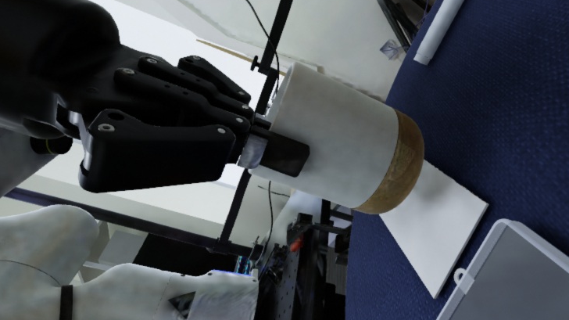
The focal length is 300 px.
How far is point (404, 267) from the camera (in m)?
0.257
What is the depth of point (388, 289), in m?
0.267
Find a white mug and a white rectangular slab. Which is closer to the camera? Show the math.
White mug: at (370, 147), depth: about 19.7 cm
White rectangular slab: at (426, 228), depth: about 23.8 cm
Comparison: 19.7 < 23.8
Closer: white mug
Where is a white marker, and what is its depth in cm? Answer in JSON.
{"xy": [439, 25], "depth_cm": 31.9}
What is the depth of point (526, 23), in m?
0.223
